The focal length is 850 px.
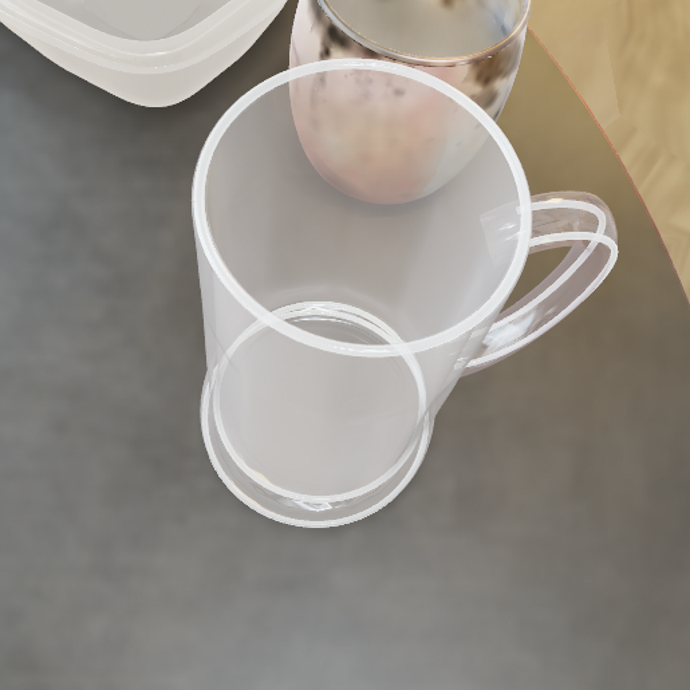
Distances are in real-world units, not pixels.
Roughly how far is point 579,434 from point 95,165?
25.3 cm

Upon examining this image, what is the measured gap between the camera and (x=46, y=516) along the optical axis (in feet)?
1.05

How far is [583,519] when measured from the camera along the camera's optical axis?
351 mm

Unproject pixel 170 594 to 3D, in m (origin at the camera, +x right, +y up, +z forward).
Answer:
(-0.066, -0.094, 0.314)

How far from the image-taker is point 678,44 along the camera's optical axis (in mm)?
1593

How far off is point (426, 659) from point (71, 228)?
240 mm

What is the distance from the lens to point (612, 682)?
12.70 inches

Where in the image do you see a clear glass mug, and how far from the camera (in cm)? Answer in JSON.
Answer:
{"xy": [335, 224], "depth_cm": 30.1}

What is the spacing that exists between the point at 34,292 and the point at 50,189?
55 mm

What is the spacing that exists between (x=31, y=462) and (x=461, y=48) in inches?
10.64

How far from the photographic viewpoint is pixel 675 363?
392mm

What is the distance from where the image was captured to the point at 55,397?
34.3cm

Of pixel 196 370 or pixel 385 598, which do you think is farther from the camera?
pixel 196 370

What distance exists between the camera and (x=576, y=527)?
34.9 centimetres

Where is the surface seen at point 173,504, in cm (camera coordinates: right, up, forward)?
(-6.8, -6.3, 32.9)

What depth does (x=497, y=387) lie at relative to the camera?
1.226 ft

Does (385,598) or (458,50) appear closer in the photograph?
(385,598)

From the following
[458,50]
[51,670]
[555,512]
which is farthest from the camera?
[458,50]
